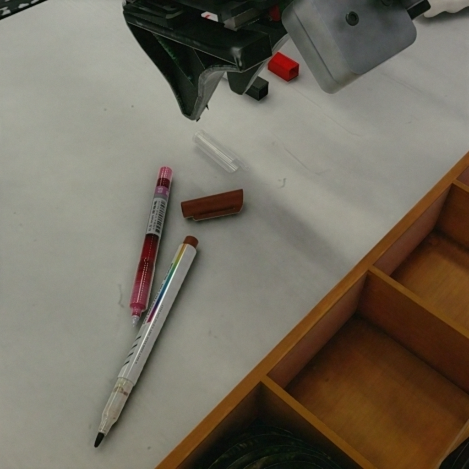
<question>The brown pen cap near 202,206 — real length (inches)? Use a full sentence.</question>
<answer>The length of the brown pen cap near 202,206 is about 1.6 in.</answer>
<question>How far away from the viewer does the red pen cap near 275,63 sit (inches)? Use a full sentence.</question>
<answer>The red pen cap near 275,63 is at a depth of 19.1 in.</answer>
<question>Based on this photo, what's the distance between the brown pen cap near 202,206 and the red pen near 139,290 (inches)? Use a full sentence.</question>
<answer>Measured in 3D, the distance from the brown pen cap near 202,206 to the red pen near 139,290 is 2.9 in.</answer>
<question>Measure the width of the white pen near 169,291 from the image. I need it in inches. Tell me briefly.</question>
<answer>The white pen near 169,291 is approximately 0.4 in in width.</answer>
